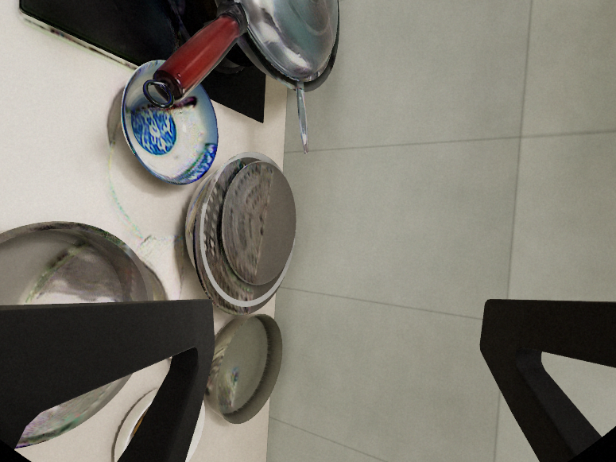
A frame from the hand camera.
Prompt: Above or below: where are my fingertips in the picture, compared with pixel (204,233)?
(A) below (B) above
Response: (A) below

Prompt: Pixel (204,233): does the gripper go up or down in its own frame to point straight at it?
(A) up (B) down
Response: (B) down

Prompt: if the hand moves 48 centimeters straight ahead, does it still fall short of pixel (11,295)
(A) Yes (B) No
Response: (B) No

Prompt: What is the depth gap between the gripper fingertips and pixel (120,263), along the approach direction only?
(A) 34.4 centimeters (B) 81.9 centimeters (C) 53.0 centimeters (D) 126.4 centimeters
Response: (A) 34.4 centimeters

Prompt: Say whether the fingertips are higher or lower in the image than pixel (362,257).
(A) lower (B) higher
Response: (A) lower

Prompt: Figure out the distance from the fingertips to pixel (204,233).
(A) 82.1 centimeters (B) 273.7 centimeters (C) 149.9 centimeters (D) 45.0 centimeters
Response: (D) 45.0 centimeters

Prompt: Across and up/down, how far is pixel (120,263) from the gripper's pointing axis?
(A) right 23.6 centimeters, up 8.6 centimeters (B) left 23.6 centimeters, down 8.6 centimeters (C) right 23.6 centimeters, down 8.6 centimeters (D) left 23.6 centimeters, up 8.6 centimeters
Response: (B) left 23.6 centimeters, down 8.6 centimeters

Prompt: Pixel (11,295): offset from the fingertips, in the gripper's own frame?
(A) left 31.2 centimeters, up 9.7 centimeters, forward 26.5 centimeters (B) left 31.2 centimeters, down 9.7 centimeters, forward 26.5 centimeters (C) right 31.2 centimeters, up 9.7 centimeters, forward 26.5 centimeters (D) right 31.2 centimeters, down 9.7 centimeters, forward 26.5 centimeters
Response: (B) left 31.2 centimeters, down 9.7 centimeters, forward 26.5 centimeters

